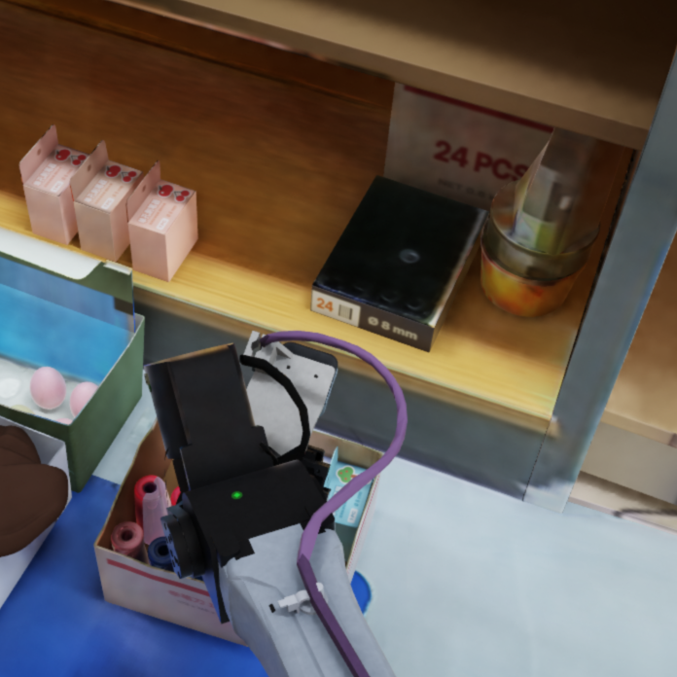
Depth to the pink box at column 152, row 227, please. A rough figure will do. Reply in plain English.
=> It's roughly 36 inches from the lens.
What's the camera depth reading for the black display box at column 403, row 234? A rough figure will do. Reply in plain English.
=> About 38 inches from the camera.
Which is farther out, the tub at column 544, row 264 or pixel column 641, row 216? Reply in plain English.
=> I think the tub at column 544, row 264.
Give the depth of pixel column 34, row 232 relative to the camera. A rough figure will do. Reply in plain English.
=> That's 39 inches.
